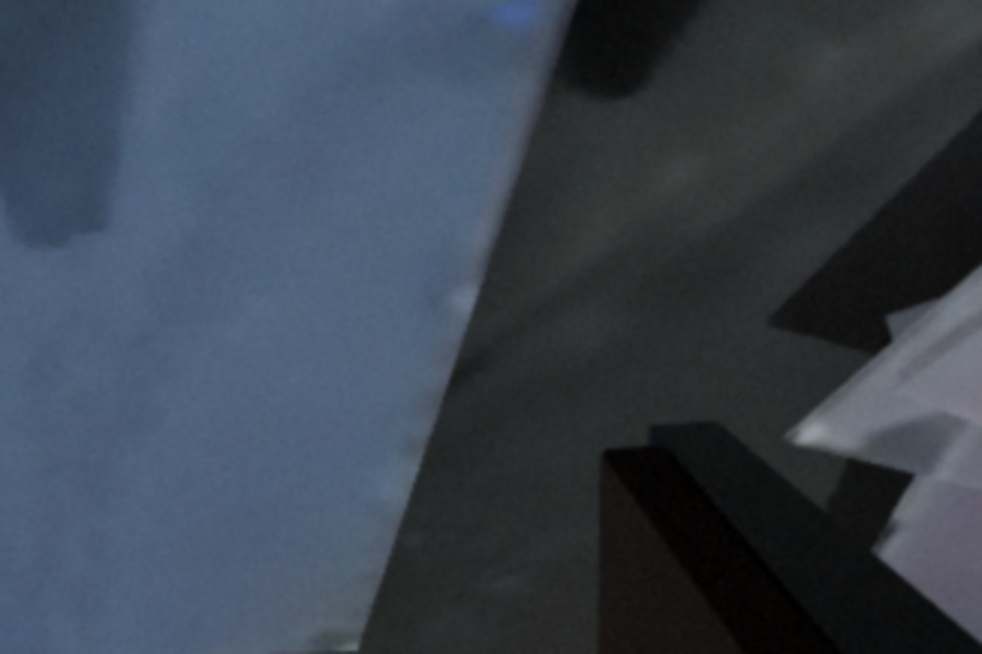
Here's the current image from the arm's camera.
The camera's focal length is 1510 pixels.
If the end effector travels 20 centimetres straight along where it's pointed, does it stop short of the spot at pixel x=944, y=562?
a) No
b) Yes
-> a)
What side-to-side motion aligns the claw with the spot at pixel x=944, y=562?
a) left by 8.2 centimetres
b) right by 8.2 centimetres
-> b)
